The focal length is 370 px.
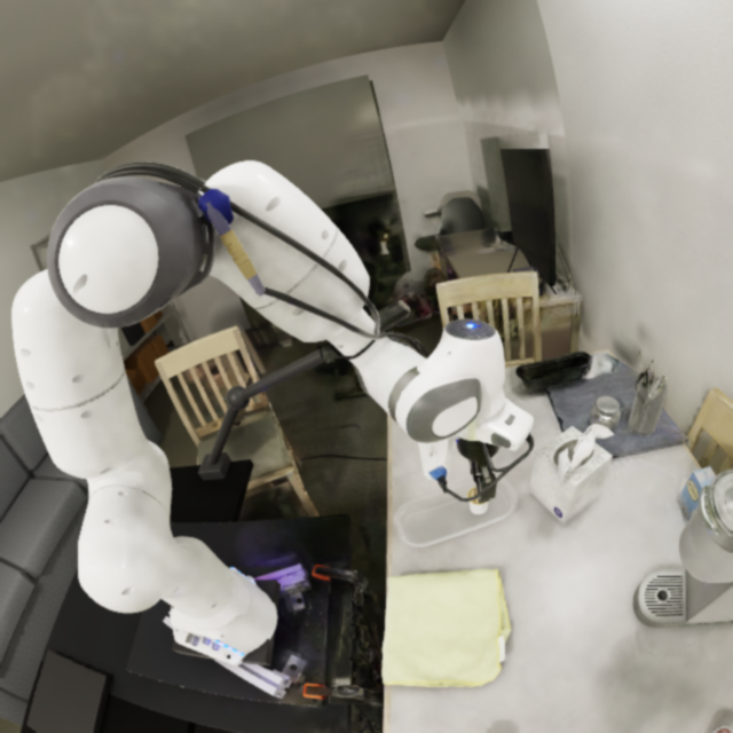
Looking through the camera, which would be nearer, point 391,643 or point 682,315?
point 391,643

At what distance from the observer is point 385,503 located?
1.659m

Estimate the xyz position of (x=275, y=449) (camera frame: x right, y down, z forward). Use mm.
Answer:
(-374, 341, 1451)

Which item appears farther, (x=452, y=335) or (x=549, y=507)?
(x=549, y=507)

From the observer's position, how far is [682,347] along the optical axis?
771 mm

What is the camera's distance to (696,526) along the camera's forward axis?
29.4cm

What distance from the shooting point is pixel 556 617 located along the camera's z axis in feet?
1.519

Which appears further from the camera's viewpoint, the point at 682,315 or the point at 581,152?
the point at 581,152

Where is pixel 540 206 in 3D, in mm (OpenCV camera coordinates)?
(640, -589, 1163)

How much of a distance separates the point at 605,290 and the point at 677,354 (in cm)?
46.9

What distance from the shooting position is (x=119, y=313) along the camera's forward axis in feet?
0.637

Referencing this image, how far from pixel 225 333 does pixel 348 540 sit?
1.099 metres

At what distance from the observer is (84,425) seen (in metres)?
0.252

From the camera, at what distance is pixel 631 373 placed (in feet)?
2.953

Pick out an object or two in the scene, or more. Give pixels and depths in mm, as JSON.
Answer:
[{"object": "clear tray", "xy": [411, 517], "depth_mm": 727}, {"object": "clear glass jar", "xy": [644, 410], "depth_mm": 678}, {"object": "drip grille", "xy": [641, 594], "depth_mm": 410}, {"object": "black tray", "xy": [551, 373], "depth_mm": 898}, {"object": "chair", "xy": [215, 345], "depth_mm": 1520}, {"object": "yellow towel", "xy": [433, 615], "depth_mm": 520}]

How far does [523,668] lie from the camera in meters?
0.407

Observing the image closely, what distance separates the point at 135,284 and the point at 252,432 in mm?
1478

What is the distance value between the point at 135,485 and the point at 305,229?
34.1cm
